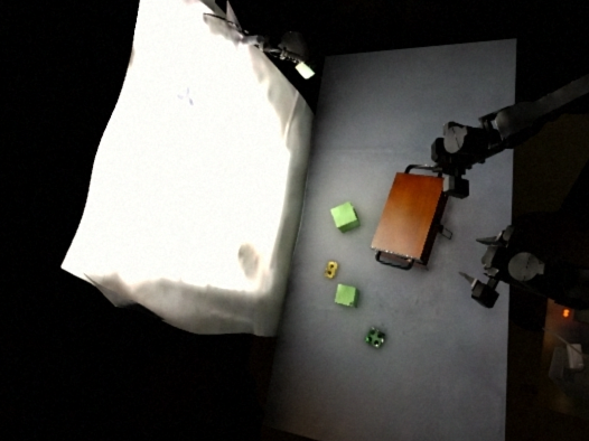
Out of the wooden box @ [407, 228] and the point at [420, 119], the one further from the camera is the point at [420, 119].
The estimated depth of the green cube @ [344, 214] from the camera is 1228 millimeters.
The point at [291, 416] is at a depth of 1171 millimeters.
